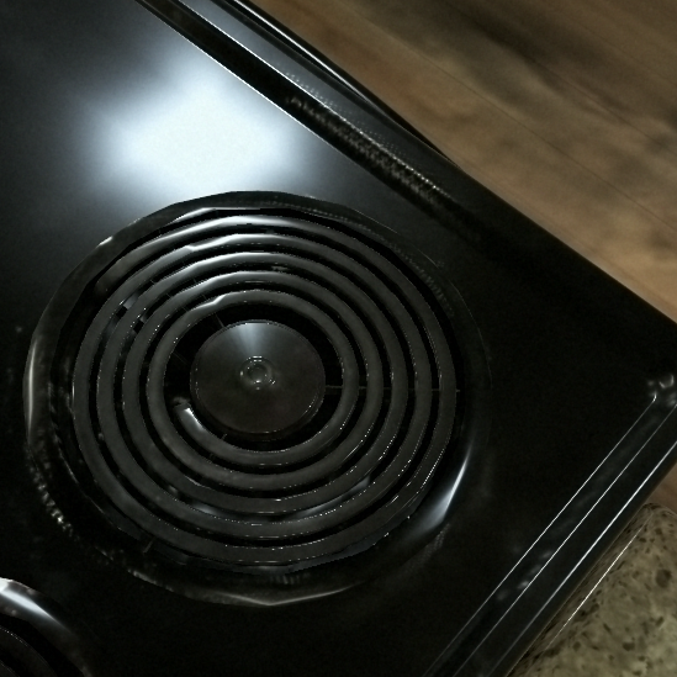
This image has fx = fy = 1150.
Prompt: Depth to the stove coil at <237, 386>, please.
A. 55 cm
B. 31 cm
Response: A

Prompt: What's the distance from my viewpoint to the spot at pixel <192, 464>?
A. 78 cm
B. 36 cm
C. 116 cm
D. 53 cm
Response: D

Prompt: How far away from the viewer does the spot at pixel <577, 646> sit?
A. 115 cm
B. 235 cm
C. 56 cm
D. 480 cm
Response: C

Prompt: farther from camera: the spot at pixel <280, 192> or the spot at pixel <99, 578>?
A. the spot at pixel <99, 578>
B. the spot at pixel <280, 192>
Response: B

Prompt: distance the stove coil at <237, 386> and the spot at pixel <640, 620>
A. 23 cm
B. 15 cm
Response: A

Prompt: How much distance separates the camera from the spot at pixel <544, 331>?
A. 117 cm
B. 59 cm
Response: B

Prompt: How much is the distance from the spot at pixel <99, 578> to the spot at pixel <280, 192>?
A. 23 cm
B. 14 cm
C. 8 cm
Response: A

Prompt: How far does the spot at pixel <640, 620> lie from the point of view of this shot?
A. 57 cm
B. 32 cm
Response: A

